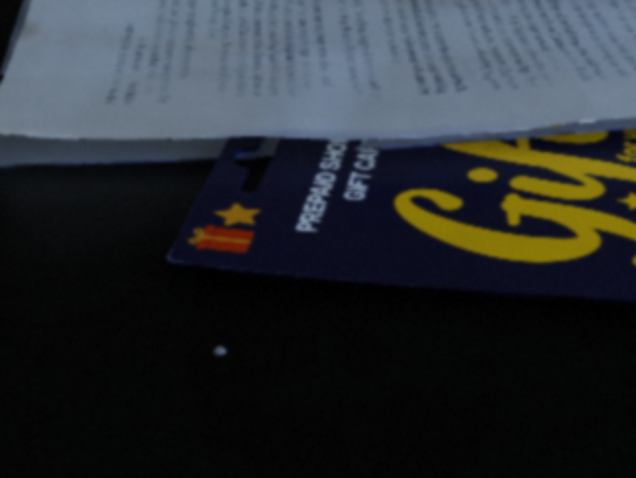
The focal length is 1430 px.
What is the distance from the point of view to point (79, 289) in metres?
0.283

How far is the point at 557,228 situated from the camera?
0.292m

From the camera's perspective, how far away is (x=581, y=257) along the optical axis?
281 mm

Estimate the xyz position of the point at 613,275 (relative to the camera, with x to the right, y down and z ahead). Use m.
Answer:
(0.057, 0.007, 0.275)

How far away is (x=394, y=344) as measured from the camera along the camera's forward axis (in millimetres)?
262

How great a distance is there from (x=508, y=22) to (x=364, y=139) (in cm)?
8.7

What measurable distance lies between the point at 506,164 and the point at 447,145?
0.016 m

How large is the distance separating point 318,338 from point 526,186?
0.068 meters

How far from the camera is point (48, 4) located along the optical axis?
406 mm

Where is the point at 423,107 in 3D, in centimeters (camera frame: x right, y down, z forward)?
(2.4, -3.0, 33.1)

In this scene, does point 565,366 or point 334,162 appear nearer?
point 565,366

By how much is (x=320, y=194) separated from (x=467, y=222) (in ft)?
0.107

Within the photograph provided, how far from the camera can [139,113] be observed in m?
0.334

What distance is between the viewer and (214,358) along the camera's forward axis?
10.27 inches

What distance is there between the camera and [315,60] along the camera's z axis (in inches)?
14.25
